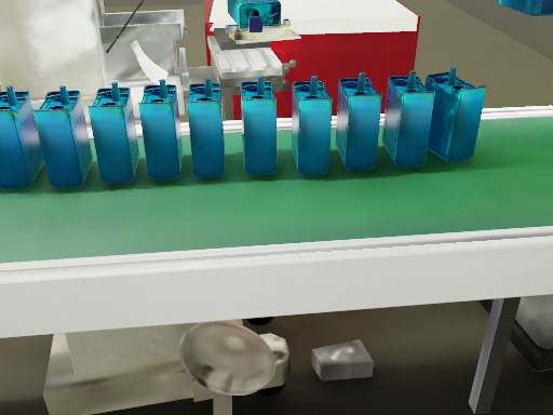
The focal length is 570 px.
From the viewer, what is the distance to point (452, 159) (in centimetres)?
89.5

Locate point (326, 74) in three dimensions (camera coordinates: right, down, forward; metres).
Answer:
(0.160, -0.426, 1.834)

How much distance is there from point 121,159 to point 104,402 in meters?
0.789

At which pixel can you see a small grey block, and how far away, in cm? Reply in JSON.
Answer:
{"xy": [327, 364], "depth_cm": 156.9}

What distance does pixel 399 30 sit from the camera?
70.40 inches

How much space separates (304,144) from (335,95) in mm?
1081

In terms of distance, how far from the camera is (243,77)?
3.632ft

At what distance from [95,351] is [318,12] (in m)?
1.204

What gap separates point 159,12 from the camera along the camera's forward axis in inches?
46.52

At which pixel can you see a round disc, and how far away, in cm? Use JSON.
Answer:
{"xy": [247, 366], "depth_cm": 120.3}

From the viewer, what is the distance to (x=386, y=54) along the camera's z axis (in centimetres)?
182.3

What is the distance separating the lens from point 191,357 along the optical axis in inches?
46.69

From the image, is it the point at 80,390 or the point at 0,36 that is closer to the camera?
the point at 0,36

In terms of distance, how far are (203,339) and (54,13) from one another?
2.299ft

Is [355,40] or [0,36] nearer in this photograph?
[0,36]

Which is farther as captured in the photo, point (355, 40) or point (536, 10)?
point (355, 40)

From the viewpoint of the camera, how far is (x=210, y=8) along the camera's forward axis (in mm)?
1889

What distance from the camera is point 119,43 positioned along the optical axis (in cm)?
109.8

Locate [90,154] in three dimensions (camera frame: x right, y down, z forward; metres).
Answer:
(-0.288, -0.083, 0.890)
